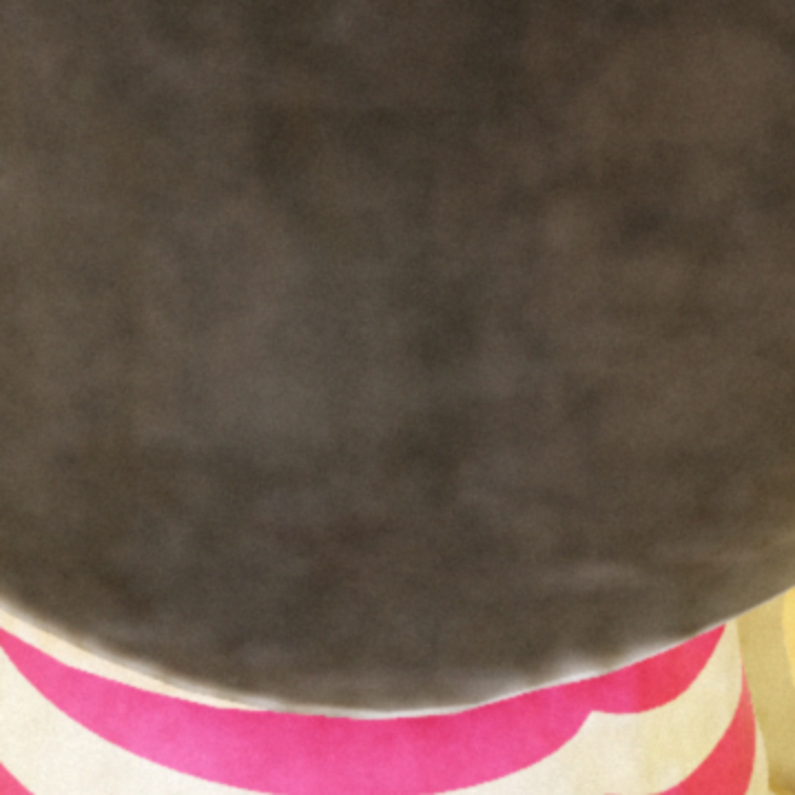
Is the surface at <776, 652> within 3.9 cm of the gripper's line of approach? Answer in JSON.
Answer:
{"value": false}
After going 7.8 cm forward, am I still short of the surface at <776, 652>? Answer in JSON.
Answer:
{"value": false}
